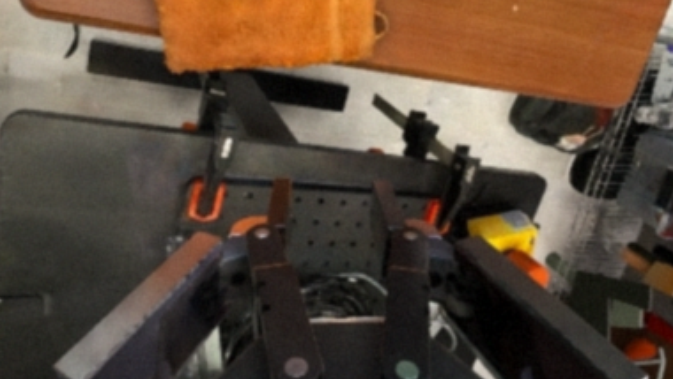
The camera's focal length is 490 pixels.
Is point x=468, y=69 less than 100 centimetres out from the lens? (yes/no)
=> Yes.
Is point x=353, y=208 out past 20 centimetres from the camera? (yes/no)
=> Yes.
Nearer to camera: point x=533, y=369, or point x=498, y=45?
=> Point x=533, y=369 is closer to the camera.
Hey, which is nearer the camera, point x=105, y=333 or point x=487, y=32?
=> Point x=105, y=333 is closest.
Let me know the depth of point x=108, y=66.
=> Roughly 97 centimetres.
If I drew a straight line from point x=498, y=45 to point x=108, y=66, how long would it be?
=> I'd say 83 centimetres.
